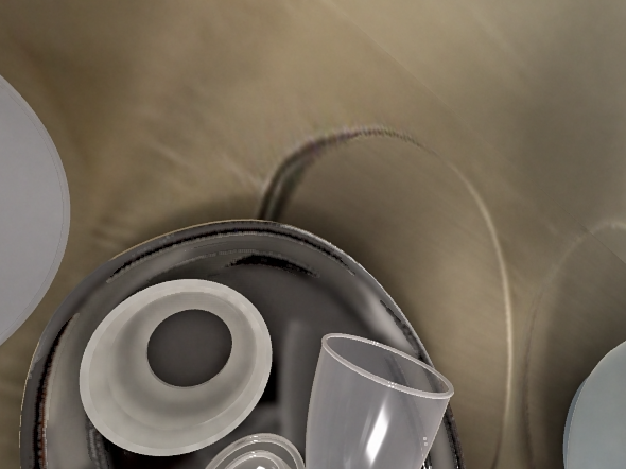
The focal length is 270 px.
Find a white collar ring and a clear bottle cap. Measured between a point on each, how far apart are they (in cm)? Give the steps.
White collar ring: pixel (123, 393), depth ≈ 8.5 cm
Clear bottle cap: pixel (385, 387), depth ≈ 7.7 cm
Difference in the image plane ≈ 8.1 cm
Depth difference = 8.5 - 7.7 = 0.8 cm
Distance = sqrt(difference in the image plane^2 + depth difference^2) = sqrt(8.1^2 + 0.8^2) = 8.1 cm
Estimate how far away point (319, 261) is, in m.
0.108
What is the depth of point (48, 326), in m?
0.072
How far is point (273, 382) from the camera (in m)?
0.109
